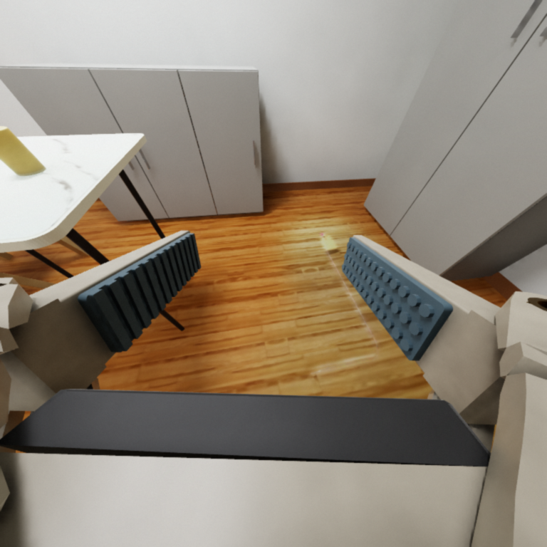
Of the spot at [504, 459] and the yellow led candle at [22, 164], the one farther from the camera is the yellow led candle at [22, 164].
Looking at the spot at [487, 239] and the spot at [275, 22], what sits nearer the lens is the spot at [487, 239].
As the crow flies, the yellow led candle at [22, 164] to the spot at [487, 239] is 1.571m.
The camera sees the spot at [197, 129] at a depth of 1.009m.
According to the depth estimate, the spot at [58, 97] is 0.845m from the camera.
